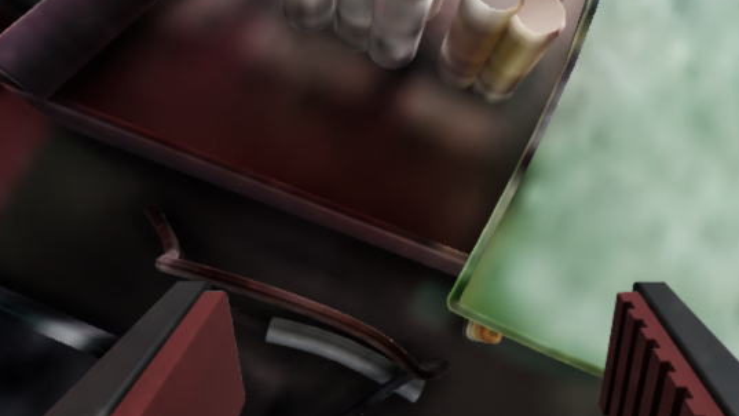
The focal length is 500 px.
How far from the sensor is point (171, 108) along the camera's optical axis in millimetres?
150

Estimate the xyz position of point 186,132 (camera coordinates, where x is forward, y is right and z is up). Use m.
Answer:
(0.149, -0.051, 0.022)

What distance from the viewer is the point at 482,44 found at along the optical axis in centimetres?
13.1

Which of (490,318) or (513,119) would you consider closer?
(490,318)

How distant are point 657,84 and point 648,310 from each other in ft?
0.39

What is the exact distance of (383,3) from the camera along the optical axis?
0.417 feet

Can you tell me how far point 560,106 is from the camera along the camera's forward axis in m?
0.15

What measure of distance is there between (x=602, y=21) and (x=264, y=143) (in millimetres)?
115

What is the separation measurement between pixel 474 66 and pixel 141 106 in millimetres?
96

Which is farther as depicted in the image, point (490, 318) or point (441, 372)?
point (441, 372)

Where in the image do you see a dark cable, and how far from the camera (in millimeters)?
(176,261), 124 millimeters

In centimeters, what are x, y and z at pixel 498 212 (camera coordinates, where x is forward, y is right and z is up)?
(14.2, 3.8, -0.1)

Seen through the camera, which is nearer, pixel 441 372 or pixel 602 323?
pixel 602 323

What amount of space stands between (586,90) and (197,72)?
11.8cm

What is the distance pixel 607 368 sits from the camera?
7.3 cm

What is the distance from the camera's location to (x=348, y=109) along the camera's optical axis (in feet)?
0.50

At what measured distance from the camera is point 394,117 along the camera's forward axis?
0.15 m

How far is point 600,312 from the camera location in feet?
0.45

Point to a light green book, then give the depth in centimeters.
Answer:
(705, 200), 14.7 centimeters
